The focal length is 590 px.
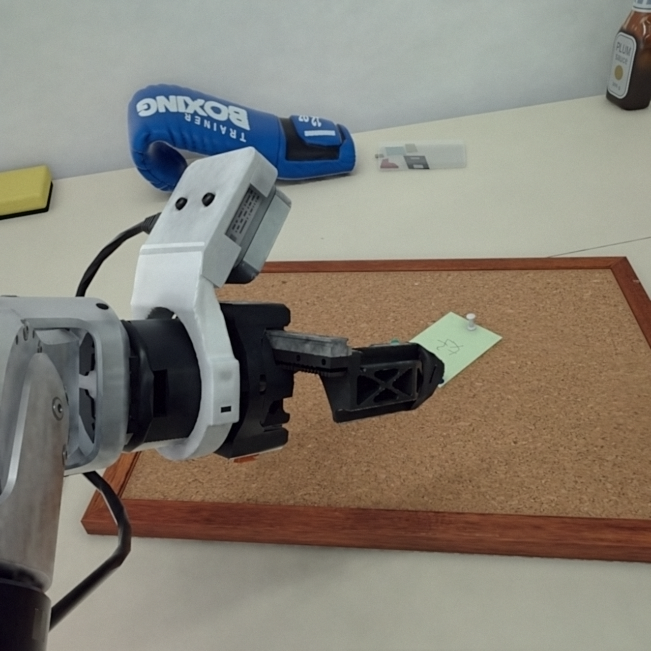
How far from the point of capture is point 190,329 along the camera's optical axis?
21.4cm

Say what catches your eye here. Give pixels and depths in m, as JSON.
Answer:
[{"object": "blue boxing glove", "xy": [170, 117], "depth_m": 0.688}, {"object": "clear plastic case", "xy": [395, 157], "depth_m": 0.777}, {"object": "yellow sponge", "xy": [33, 184], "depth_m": 0.761}]

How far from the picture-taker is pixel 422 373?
0.253 meters

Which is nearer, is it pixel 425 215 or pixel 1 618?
pixel 1 618

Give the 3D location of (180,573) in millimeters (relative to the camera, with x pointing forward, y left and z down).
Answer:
(348, 85, 145)

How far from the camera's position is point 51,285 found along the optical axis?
614mm

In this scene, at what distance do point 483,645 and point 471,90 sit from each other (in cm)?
79.8

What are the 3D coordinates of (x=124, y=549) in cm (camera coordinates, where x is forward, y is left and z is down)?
(22.2, 7.5, 8.4)

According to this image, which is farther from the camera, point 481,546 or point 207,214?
point 481,546

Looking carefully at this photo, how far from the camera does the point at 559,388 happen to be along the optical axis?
422 millimetres

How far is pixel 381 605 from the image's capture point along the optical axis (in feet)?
1.061

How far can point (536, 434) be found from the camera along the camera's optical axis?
1.283 feet

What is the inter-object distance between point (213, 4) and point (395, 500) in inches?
26.52

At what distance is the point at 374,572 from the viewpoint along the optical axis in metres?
0.339

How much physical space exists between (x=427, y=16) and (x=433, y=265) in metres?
0.455

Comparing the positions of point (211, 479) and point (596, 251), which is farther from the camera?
point (596, 251)

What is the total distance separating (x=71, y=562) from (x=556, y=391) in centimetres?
33.6

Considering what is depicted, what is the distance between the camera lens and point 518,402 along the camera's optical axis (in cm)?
41.5
